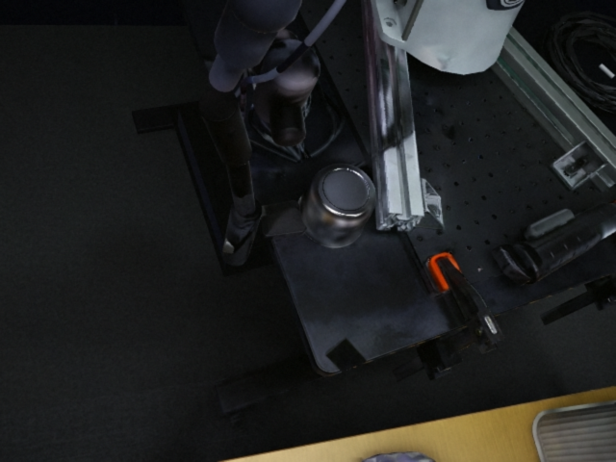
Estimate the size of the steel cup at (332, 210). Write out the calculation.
Actual span ≈ 8.9 cm
Endpoints: (315, 243), (356, 167)
Span in the image = √((356 - 315)² + (243 - 167)²) = 86 px
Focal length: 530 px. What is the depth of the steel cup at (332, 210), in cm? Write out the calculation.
Depth = focal length × actual span / span in the image = 530 × 8.9 / 86 = 54.8 cm
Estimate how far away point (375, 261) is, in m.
0.564
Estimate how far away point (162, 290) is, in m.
1.343
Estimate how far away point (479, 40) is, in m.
0.602
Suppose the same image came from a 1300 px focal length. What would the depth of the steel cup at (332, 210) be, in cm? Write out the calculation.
Depth = focal length × actual span / span in the image = 1300 × 8.9 / 86 = 134.5 cm
